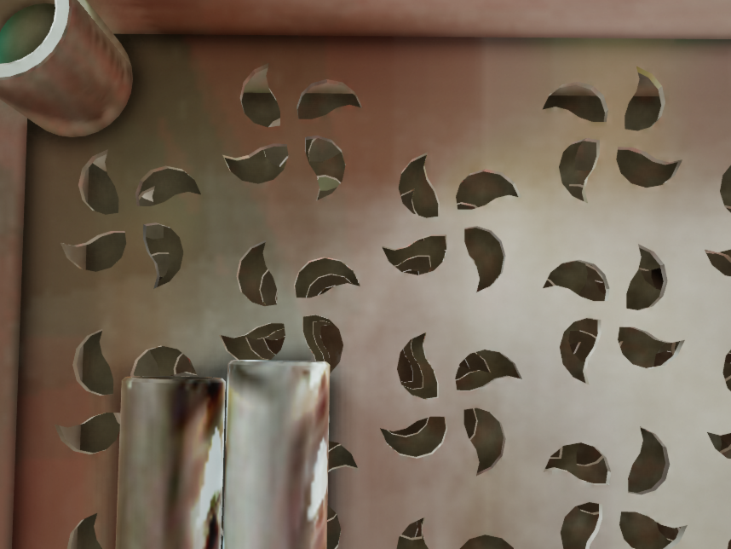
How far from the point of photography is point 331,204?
153 mm

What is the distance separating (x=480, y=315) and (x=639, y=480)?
5.8 cm

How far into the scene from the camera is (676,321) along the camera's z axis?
0.499ft

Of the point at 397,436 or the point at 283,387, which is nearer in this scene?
the point at 283,387

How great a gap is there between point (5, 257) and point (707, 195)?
10.9 centimetres

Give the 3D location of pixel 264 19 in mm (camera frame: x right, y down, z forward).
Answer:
(-15, -39, 147)

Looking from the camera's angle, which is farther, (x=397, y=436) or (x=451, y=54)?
(x=397, y=436)

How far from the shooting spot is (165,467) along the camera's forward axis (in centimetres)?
13.5

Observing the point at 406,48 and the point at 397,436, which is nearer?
the point at 406,48

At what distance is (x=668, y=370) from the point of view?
151 millimetres

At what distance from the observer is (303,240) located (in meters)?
0.153

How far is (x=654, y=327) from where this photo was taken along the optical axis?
0.152m

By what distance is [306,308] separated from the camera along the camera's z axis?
0.152 meters

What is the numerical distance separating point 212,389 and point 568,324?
56mm

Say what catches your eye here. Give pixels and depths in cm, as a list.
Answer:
- white pole (261, 442): 13.5 cm

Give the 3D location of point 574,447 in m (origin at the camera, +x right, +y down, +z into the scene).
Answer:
(0.040, 0.033, 0.186)

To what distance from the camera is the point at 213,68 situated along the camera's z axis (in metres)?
0.155

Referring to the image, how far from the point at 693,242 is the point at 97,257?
0.360ft
